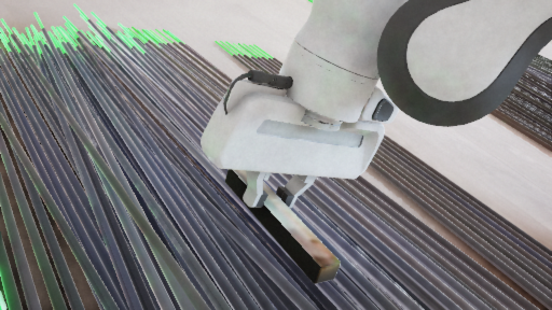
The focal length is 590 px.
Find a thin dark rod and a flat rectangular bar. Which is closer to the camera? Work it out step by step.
Thin dark rod: at (528, 286), depth ≈ 75.7 cm
Flat rectangular bar: at (285, 225), depth ≈ 57.0 cm
Compare the depths: 57.0 < 75.7
Closer to the camera: flat rectangular bar
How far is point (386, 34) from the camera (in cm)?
43.2
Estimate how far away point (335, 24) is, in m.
0.507
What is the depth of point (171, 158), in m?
0.753
